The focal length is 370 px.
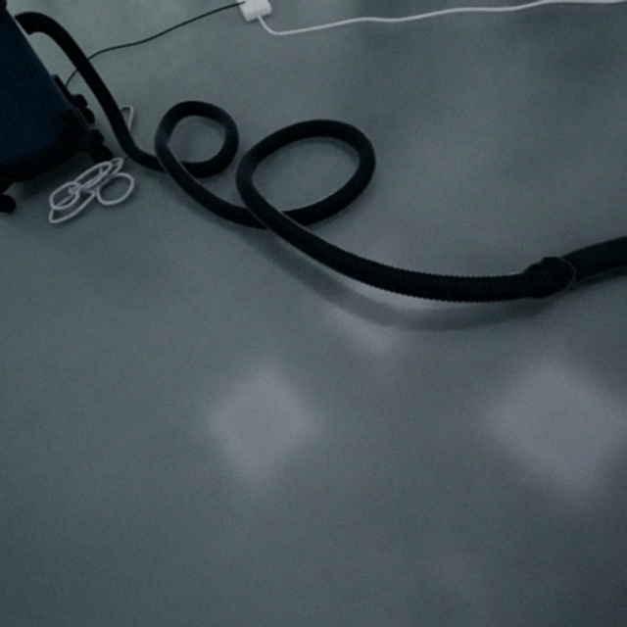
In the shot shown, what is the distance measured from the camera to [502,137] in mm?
740

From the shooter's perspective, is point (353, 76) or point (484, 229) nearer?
point (484, 229)

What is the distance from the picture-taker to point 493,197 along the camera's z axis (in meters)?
0.66

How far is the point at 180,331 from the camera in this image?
2.059 feet

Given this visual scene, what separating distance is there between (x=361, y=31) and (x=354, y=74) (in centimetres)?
25.5

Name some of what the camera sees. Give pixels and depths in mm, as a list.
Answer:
- tangled cord (78, 188): 874 mm
- black vacuum hose (389, 278): 515 mm

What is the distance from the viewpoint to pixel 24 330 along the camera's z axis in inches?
27.54

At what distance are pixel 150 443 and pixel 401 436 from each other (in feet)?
1.16

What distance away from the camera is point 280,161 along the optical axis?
2.747 ft

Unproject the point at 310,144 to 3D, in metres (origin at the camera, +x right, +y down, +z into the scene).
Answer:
(-0.008, -0.392, 0.851)

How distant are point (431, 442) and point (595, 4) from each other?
1222mm

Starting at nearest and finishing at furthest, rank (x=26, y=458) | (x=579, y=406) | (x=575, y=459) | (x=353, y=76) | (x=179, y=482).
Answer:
1. (x=575, y=459)
2. (x=579, y=406)
3. (x=179, y=482)
4. (x=26, y=458)
5. (x=353, y=76)

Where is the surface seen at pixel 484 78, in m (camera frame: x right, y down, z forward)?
(0.401, -0.550, 0.861)

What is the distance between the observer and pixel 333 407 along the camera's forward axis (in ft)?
1.66

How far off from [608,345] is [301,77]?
987 millimetres

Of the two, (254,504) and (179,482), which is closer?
(254,504)

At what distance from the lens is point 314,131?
0.83m

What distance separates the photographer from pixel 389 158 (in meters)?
0.77
